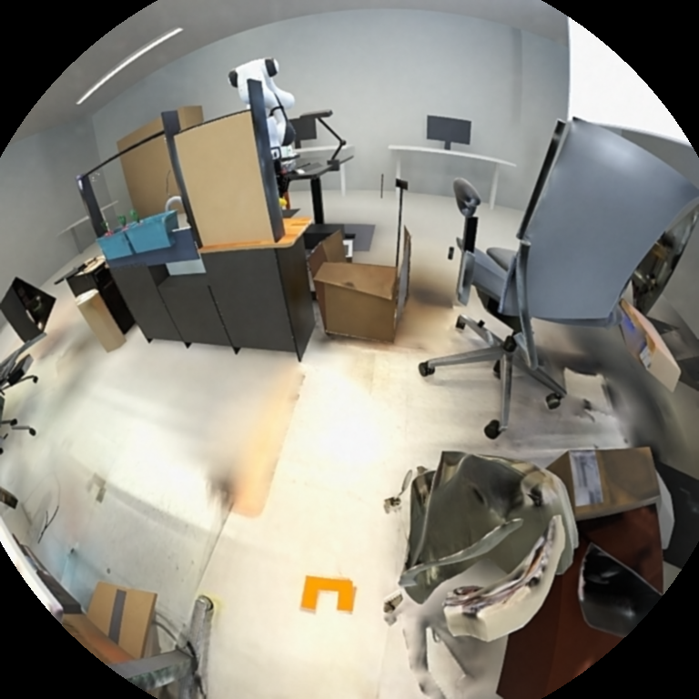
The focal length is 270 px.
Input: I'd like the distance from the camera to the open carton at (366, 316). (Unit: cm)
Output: Its depth is about 126.6 cm.
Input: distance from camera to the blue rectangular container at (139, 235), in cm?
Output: Somewhere near 81.1 cm.
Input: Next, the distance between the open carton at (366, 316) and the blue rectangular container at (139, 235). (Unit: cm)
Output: About 107.2 cm.
